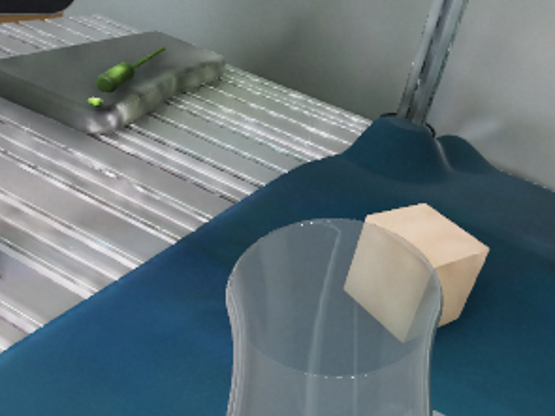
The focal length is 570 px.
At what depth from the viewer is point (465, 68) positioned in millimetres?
663

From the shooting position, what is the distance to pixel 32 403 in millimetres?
278

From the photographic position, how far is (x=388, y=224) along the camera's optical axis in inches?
14.23

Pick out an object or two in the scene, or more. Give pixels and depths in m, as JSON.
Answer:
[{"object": "clear container", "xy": [318, 368], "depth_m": 0.167}, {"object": "dark grey slab", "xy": [78, 66], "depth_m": 0.597}]

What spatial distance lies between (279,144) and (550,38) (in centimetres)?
31.7

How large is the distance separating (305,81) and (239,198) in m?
0.337

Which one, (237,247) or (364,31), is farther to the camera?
(364,31)

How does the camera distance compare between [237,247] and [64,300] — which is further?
[237,247]

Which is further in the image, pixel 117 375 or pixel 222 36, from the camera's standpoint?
pixel 222 36

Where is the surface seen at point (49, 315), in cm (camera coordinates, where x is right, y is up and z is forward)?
(-12.6, -6.0, 33.1)

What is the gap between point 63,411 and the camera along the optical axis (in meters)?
0.277

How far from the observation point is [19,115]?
1.768 ft

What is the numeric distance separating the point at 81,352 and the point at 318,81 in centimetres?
53.7

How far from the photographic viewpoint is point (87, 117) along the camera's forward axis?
520 mm

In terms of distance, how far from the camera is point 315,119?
679mm

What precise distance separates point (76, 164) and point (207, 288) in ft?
0.596

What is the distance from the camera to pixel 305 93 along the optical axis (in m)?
0.779

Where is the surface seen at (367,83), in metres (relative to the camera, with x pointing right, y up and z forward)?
(0.116, 0.158, 0.730)
